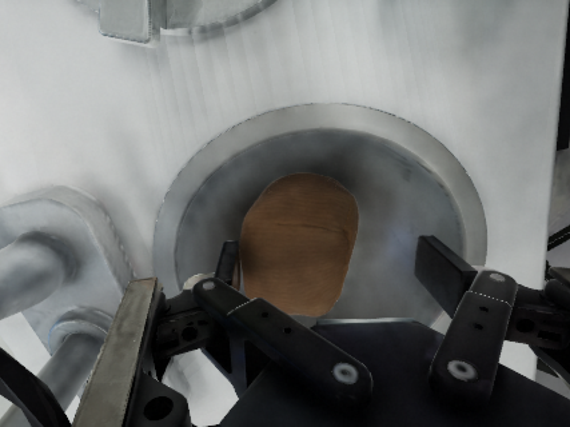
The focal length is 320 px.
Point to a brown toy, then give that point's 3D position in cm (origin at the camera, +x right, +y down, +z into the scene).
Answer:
[297, 254], at (0.5, 1.8, 14.8)

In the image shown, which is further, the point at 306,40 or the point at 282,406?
the point at 306,40

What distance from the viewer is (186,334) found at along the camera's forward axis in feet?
0.35

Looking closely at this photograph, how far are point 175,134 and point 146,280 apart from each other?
0.218ft

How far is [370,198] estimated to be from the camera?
20.7 centimetres

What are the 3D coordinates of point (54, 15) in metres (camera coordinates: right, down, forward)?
(-0.090, -0.077, 0.121)

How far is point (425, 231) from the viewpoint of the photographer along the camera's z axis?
7.36 inches

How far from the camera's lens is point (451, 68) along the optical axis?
0.13m

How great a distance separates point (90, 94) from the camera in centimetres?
13.2

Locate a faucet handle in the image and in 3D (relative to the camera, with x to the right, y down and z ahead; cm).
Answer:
[48, 258], at (-10.1, 1.9, 13.3)

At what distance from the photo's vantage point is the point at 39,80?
0.13 meters

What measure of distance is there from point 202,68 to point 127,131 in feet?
0.14

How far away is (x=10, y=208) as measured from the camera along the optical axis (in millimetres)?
135

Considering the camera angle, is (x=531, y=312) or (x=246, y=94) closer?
(x=531, y=312)

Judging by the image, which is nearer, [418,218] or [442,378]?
[442,378]

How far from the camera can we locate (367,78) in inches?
5.22

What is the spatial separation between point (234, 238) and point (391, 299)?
107 mm

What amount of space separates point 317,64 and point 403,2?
0.04 meters

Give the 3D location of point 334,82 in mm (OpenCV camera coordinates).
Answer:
(20, -53, 133)
